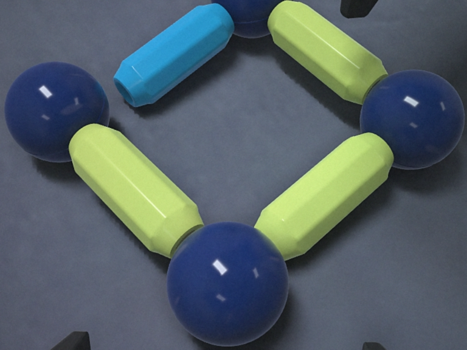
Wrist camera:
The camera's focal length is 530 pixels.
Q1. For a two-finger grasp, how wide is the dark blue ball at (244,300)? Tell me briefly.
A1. The dark blue ball at (244,300): about 3.3 centimeters.

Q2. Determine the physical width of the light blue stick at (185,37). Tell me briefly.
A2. About 1.9 centimeters, judging by the image.

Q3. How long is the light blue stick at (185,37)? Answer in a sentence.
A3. I'd guess 5.2 centimeters.

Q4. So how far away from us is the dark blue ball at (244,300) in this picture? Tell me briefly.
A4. Around 13.4 centimeters.

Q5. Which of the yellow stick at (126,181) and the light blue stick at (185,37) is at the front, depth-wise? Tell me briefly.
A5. The yellow stick, it seems.

